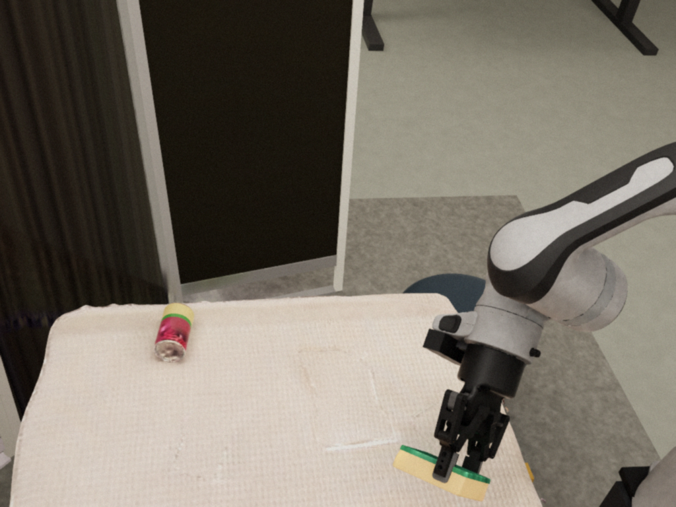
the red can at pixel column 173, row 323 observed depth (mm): 1214
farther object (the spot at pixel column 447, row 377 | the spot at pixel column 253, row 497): spot at pixel column 447, row 377
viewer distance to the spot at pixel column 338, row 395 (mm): 1212
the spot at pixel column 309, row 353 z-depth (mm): 1270
